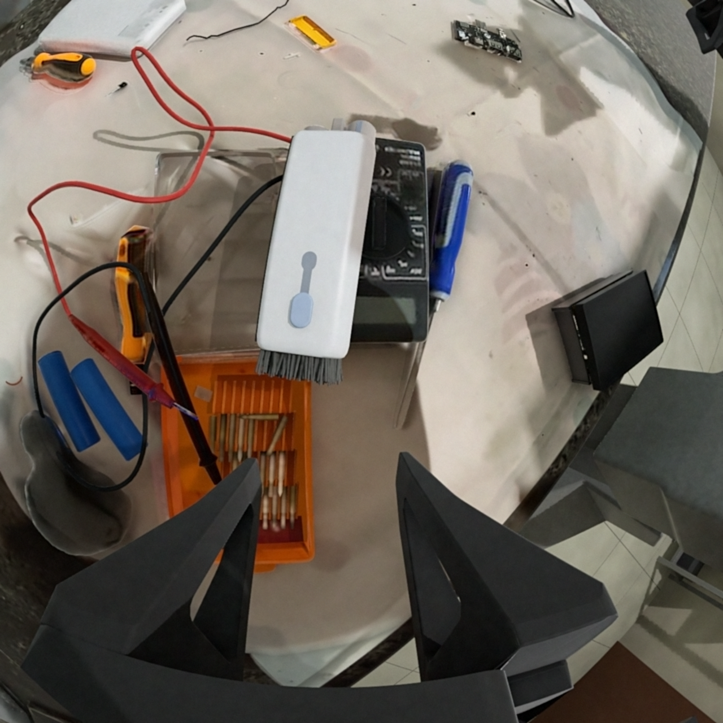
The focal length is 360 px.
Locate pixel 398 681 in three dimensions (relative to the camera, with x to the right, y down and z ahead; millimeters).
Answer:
(156, 1349, 1091)

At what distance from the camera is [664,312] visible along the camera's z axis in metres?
1.208

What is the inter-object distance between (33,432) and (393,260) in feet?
0.786

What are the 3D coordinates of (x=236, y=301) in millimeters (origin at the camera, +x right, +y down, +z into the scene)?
(-70, -33, 192)

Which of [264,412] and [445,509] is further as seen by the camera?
[264,412]

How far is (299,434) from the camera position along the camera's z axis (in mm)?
203

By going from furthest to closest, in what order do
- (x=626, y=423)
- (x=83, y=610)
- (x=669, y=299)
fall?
(x=669, y=299)
(x=626, y=423)
(x=83, y=610)

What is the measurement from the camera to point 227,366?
0.634 feet

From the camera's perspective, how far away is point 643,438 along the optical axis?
0.325 metres

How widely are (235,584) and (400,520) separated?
5.3cm

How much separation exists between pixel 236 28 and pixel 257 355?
243 millimetres

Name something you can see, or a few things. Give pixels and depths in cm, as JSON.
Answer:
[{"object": "black circuit board", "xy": [475, 39], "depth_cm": 20.1}, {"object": "black plastic case", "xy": [575, 364], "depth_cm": 23.1}, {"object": "blue battery", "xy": [125, 441], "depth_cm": 17.1}, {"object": "black case lid", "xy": [624, 311], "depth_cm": 21.0}]

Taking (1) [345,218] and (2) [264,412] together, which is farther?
(2) [264,412]

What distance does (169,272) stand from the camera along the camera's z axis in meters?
0.183

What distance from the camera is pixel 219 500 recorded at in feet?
0.251

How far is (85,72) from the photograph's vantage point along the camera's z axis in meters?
0.142

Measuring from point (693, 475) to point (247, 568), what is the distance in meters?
0.395

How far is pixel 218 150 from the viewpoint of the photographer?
0.177 meters
